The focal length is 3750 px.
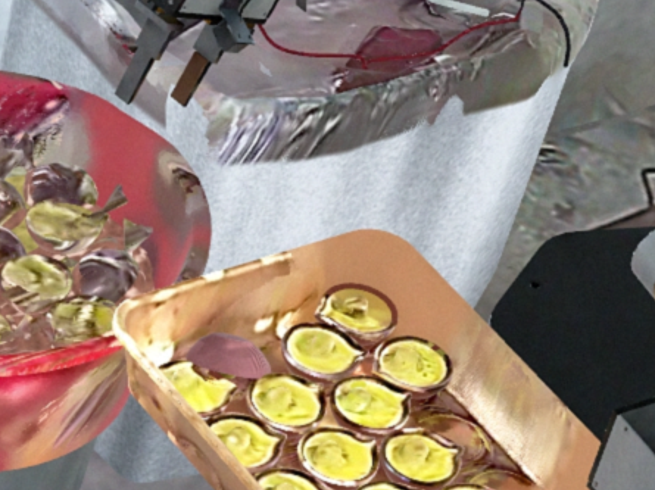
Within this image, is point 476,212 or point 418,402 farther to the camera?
point 476,212

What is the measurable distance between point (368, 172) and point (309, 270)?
0.305 metres

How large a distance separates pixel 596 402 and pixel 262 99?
16.84 inches

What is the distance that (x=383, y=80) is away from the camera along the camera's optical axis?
3.603m

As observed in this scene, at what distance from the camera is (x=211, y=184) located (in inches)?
137.36

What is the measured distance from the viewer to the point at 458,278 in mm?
3798

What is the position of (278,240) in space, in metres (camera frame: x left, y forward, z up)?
(0.046, 3.573, 0.004)

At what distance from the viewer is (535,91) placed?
365.0 centimetres

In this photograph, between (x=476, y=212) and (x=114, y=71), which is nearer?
(x=114, y=71)

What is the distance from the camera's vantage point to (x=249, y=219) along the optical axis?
139.36 inches

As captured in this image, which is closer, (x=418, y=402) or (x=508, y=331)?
(x=418, y=402)

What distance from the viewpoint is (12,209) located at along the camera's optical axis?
11.414 feet

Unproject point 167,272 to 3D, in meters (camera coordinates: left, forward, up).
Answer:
(0.148, 3.459, -0.026)

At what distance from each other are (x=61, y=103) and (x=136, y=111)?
80mm

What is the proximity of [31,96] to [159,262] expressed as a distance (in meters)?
0.212

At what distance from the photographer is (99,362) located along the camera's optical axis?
330.8cm

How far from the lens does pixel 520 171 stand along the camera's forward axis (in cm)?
378.0
